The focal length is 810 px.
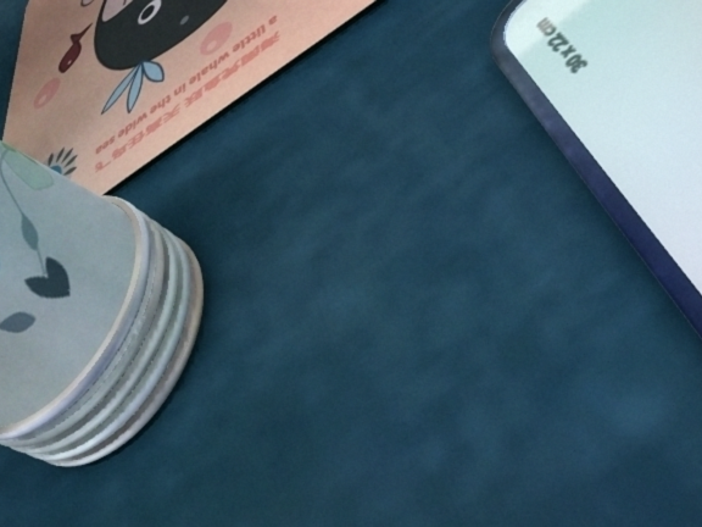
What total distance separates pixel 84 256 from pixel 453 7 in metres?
0.117

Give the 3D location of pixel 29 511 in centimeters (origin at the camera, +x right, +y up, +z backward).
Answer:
(-8.7, -6.7, -21.7)

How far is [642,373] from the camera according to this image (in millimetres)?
140

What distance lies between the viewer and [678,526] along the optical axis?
0.411ft

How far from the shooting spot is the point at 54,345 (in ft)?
0.606

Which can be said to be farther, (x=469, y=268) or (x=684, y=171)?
(x=469, y=268)

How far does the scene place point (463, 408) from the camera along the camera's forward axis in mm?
157

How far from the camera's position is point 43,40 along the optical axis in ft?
1.244

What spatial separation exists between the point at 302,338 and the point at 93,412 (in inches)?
2.20

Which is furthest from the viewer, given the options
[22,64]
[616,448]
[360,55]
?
[22,64]

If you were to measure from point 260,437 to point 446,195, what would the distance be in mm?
70

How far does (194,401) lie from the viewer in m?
0.201

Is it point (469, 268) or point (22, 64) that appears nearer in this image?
point (469, 268)

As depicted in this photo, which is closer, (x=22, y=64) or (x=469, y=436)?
(x=469, y=436)

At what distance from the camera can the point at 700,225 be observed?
142mm

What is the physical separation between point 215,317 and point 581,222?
0.324 feet

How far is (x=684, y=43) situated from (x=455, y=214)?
0.188 feet

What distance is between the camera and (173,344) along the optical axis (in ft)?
0.668

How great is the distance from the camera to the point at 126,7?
340mm

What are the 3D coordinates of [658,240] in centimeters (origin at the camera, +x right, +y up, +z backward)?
(5.5, 0.4, -14.5)

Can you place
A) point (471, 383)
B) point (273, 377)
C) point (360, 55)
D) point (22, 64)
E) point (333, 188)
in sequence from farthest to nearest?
point (22, 64) → point (360, 55) → point (333, 188) → point (273, 377) → point (471, 383)

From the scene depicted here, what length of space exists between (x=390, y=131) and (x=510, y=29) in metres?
0.038

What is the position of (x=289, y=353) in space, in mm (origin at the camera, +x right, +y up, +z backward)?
(-15, -21, -190)
